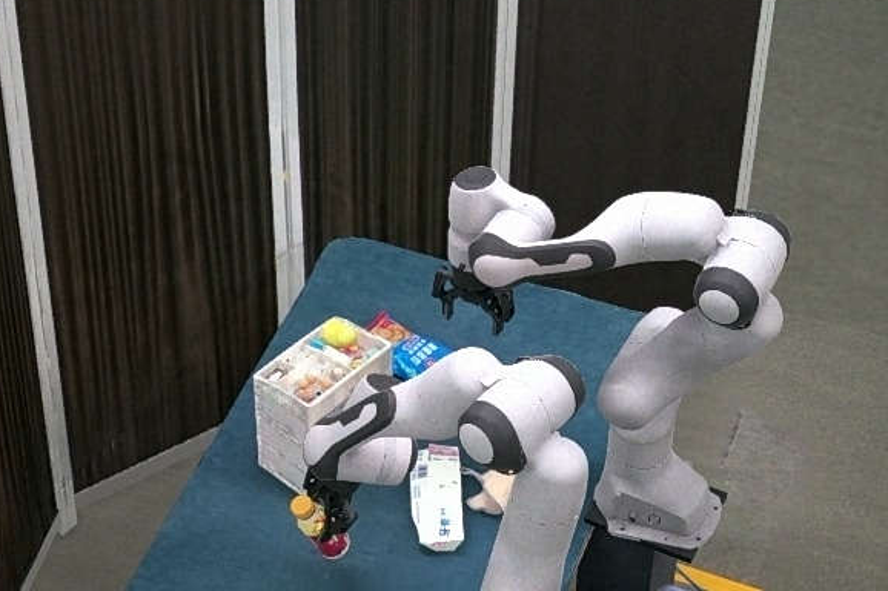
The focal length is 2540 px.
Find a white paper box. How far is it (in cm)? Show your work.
Location: (434, 470)
Endpoints: (412, 498), (460, 496)
Size in pixels = √((460 − 412)² + (498 − 496)²) = 48 px
Physical size ≈ 8.6 cm
Depth = focal length × physical size ÷ size in pixels = 2540 × 8.6 ÷ 48 = 455.1 cm
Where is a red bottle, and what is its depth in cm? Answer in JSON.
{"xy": [338, 550], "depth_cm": 432.4}
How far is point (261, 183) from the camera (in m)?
5.135
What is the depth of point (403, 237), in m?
5.508
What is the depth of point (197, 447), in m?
5.504
